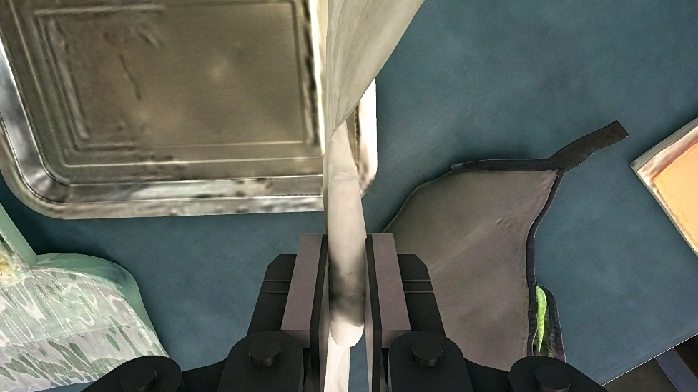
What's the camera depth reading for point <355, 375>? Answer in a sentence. The depth of point <355, 375> is 44.5 cm.
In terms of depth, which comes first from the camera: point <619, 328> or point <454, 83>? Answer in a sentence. When point <619, 328> and point <454, 83> are compared by distance to the camera, the closer is point <454, 83>.
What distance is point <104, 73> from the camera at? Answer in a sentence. Point <104, 73> sits 32.7 cm from the camera.
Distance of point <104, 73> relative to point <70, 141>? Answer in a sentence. A string stretched from point <70, 141> to point <104, 73> would measure 5.8 cm.
